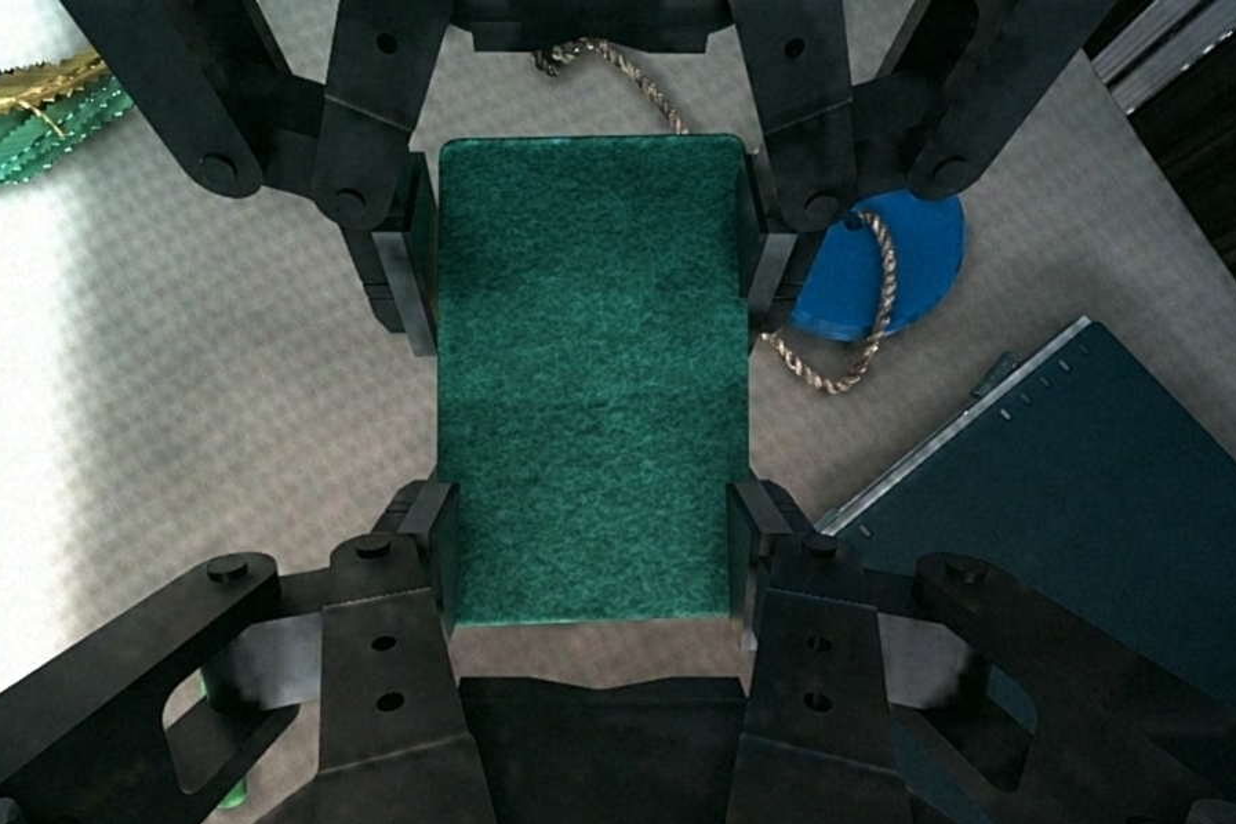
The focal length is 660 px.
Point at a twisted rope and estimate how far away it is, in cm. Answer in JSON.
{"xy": [889, 254], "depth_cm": 29.0}
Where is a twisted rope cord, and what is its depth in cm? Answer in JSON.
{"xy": [628, 69], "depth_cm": 32.0}
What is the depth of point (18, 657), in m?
0.28
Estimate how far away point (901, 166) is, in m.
0.10
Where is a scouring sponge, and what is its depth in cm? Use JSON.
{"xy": [551, 467], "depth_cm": 12.2}
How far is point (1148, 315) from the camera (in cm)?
30.8
